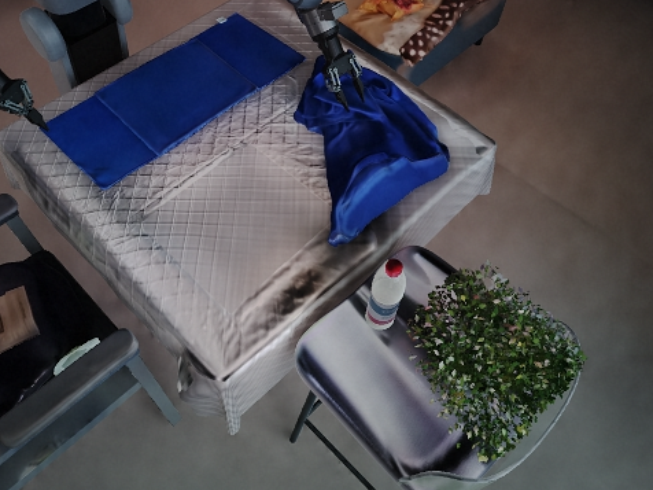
**Question:** Of the potted plant at pixel (465,369) and the folded blue towel at pixel (157,106), which is a longer way from the camera?
**Answer:** folded blue towel

**Question:** How much distance separates the camera from pixel (498,176), in m?
**Answer:** 2.42

**Question:** Estimate the distance between the camera and pixel (229,52). Use m.
**Answer:** 1.67

**Question:** Checking: how far is the black clothing at pixel (19,378) from the folded blue towel at pixel (157,106), in m?
**Answer:** 0.75

**Question:** Can you tell me which is farther away, the black clothing at pixel (19,378) or pixel (560,283)?
**Answer:** pixel (560,283)

